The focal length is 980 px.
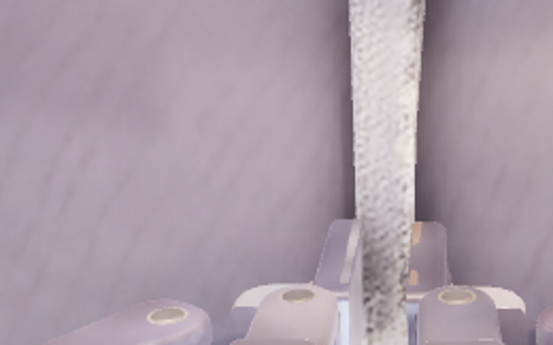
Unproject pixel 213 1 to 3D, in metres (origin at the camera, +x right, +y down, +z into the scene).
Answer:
(-0.013, -0.036, 0.212)

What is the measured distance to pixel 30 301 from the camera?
217mm

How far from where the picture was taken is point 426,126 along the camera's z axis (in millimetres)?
204

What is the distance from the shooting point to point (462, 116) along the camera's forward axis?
0.203 metres

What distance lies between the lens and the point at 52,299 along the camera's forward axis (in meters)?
0.216

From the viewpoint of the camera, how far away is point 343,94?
0.207 metres

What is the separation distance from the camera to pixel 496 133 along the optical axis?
0.660 feet

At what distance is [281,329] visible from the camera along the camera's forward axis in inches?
5.49

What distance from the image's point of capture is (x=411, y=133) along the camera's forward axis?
0.621ft

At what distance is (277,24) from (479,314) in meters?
0.091

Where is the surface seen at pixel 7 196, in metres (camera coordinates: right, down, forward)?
(-0.055, 0.005, 0.218)

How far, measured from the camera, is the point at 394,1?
0.193m

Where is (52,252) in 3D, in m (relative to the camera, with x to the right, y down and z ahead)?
(-0.046, 0.017, 0.216)
